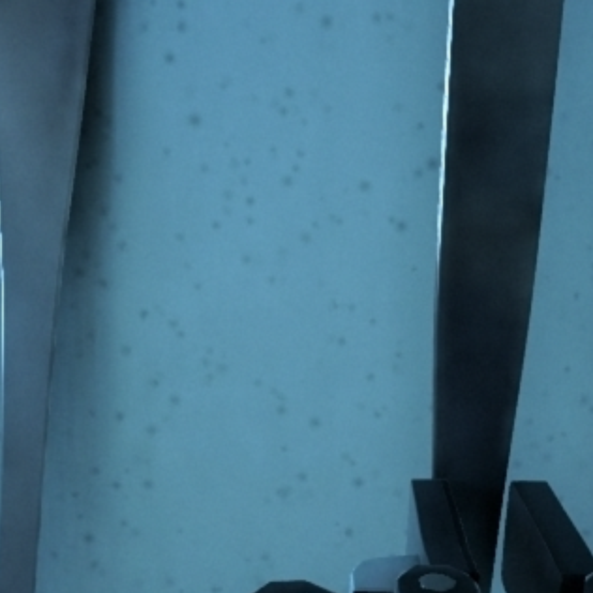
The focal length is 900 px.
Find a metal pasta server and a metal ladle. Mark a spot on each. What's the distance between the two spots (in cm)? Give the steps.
Metal pasta server: pixel (53, 25), depth ≈ 18.8 cm
Metal ladle: pixel (473, 359), depth ≈ 15.9 cm
Offset across the image ≈ 10.9 cm
Depth offset = 18.8 − 15.9 = 2.9 cm
Straight-line distance = √(offset across the image² + depth offset²) = √(10.9² + 2.9²) = 11.3 cm
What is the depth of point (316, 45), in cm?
19.4
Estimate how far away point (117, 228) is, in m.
0.20
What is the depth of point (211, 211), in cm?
20.3
